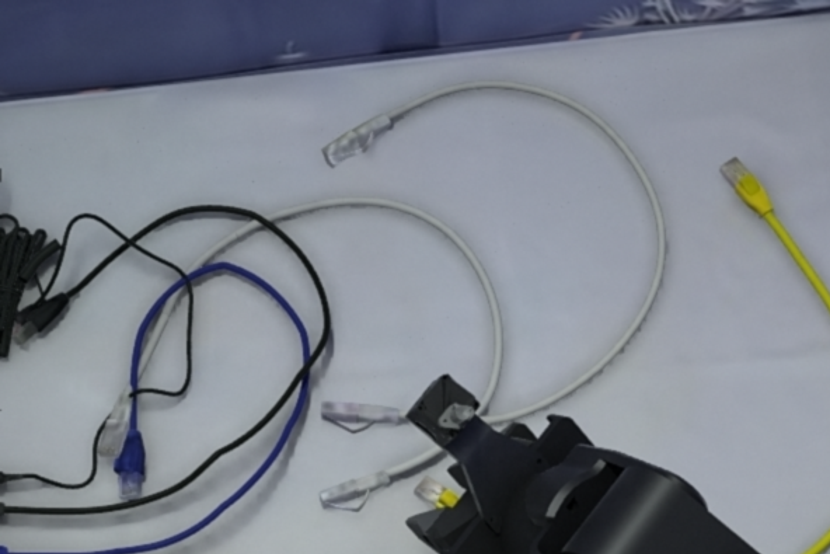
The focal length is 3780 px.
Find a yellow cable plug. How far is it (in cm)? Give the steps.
Location: (753, 194)
Opposite edges: (727, 161), (766, 214)
Size in the image = √((766 − 727)² + (214 − 161)²) = 66 px
Actual size ≈ 4.0 cm
Distance = focal length × actual size / size in the image = 3780 × 4.0 / 66 = 229.1 cm
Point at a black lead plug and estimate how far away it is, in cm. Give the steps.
Location: (53, 307)
Opposite edges: (12, 333), (68, 296)
Size in the image = √((68 − 12)² + (333 − 296)²) = 67 px
Actual size ≈ 3.8 cm
Distance = focal length × actual size / size in the image = 3780 × 3.8 / 67 = 214.4 cm
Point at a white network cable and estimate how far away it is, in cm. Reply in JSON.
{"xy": [574, 387], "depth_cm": 212.8}
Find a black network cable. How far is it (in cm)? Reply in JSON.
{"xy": [181, 483], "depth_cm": 208.4}
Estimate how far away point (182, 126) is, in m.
2.191
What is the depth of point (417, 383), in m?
2.133
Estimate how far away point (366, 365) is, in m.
2.136
